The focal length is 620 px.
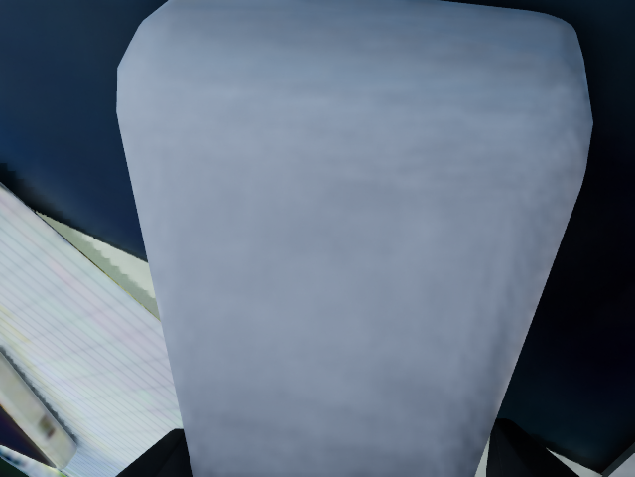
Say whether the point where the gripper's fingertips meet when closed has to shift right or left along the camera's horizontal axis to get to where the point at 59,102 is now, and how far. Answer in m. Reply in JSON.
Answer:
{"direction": "left", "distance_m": 0.047}

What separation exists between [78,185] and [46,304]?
0.05 meters

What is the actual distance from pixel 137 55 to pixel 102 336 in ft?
0.39

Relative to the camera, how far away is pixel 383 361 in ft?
0.20

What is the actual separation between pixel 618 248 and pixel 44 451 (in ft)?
0.72

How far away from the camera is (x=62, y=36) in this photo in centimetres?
9.1

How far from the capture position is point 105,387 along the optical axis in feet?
0.61

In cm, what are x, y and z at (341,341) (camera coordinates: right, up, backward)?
(0.2, -1.0, -6.2)

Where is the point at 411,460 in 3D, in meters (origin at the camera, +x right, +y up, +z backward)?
(0.011, -0.026, -0.072)

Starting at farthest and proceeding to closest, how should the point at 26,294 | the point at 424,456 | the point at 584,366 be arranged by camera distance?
1. the point at 26,294
2. the point at 584,366
3. the point at 424,456

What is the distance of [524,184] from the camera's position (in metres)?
0.05

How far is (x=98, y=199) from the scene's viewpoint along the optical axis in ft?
0.39

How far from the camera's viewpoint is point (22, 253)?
14.1cm

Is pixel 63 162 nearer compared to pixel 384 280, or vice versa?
pixel 384 280

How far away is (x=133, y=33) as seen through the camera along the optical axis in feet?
0.28

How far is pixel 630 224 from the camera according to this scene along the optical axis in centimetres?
7.6

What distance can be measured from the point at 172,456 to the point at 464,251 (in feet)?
0.23

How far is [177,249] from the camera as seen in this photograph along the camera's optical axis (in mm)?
59

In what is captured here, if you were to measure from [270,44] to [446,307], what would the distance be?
2.7cm

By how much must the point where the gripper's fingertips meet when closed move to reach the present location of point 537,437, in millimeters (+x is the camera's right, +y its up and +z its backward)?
(38, 0, -7)

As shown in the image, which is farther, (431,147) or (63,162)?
(63,162)

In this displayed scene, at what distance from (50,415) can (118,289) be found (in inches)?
4.65

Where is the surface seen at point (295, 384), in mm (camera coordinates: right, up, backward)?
(-2, -16, -68)

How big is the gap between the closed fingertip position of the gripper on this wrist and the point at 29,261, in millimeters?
84

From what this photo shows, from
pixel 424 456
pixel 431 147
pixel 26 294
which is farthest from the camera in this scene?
pixel 26 294

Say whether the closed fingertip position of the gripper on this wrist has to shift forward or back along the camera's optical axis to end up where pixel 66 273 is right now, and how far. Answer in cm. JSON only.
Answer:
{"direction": "forward", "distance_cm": 2.8}

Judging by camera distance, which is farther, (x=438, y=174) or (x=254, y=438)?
(x=254, y=438)
